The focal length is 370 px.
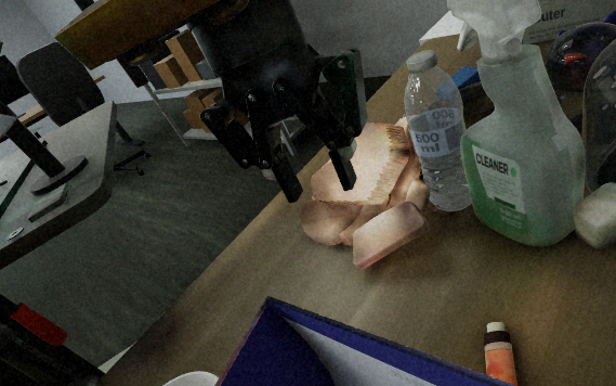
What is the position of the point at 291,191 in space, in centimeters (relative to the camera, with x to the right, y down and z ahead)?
(-1.4, -0.1, 33.2)

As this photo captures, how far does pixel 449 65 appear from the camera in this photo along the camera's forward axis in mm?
823

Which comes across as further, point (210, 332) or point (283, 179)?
point (210, 332)

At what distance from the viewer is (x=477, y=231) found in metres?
0.43

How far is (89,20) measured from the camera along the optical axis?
0.656 ft

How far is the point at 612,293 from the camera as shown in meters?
0.32

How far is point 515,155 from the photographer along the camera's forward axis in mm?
330

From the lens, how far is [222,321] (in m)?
0.49

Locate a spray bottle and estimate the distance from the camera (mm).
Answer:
[522,176], 333 mm

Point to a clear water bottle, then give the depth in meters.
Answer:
(436, 140), 0.412 meters

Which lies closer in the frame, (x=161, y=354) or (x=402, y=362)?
(x=402, y=362)

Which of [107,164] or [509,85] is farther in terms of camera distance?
[107,164]

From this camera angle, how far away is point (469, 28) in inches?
13.22

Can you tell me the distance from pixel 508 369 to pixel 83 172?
0.56 metres

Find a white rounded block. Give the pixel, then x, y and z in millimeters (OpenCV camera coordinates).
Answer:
[595,211], at (275, 18, 339)

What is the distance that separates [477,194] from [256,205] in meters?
1.76

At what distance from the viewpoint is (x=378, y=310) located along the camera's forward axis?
0.41m

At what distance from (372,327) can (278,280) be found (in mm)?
164

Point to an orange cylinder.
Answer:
(496, 343)

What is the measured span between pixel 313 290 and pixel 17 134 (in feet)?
1.43

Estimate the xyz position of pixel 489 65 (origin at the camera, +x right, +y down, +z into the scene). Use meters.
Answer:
(0.157, -0.109, 0.316)
